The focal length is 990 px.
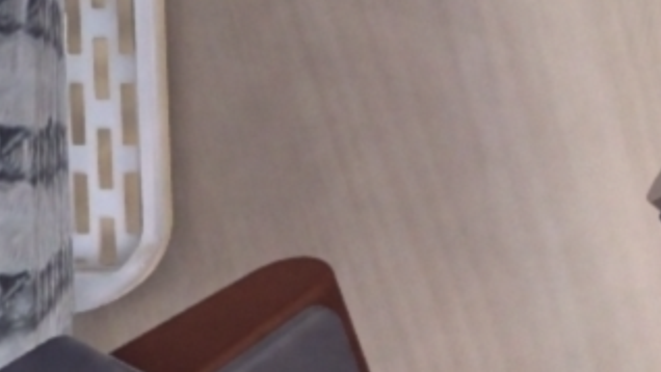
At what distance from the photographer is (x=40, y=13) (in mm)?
240

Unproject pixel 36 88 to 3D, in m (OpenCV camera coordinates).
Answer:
(-0.067, -0.022, 0.238)

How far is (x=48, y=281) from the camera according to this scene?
263mm

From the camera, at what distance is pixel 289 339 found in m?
0.127

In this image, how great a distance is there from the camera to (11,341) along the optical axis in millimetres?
233

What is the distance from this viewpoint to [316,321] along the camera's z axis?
0.424ft

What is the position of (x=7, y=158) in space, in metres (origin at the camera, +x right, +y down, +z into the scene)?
(-0.071, -0.006, 0.230)

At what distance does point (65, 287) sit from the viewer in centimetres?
29.1

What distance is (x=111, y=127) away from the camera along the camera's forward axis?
1.193ft

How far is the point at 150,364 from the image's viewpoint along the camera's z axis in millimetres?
129

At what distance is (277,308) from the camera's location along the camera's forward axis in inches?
5.18
